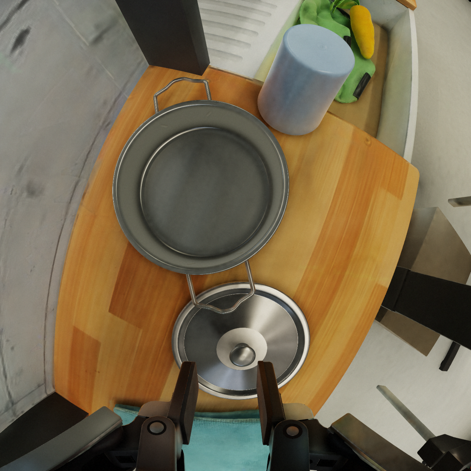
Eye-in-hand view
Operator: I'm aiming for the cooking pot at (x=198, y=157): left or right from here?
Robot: left
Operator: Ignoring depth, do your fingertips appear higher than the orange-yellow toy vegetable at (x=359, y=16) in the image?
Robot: no
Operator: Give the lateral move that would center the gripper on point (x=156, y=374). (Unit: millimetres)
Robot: 58 millimetres left
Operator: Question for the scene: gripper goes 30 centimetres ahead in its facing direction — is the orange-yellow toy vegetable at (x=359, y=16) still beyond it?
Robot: no
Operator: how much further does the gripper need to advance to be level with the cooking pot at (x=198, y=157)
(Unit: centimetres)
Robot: 5.9 centimetres
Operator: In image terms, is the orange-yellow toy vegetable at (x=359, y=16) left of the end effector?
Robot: no
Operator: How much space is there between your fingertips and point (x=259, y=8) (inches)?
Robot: 11.5 inches
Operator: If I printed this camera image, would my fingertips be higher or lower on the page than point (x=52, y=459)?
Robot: higher
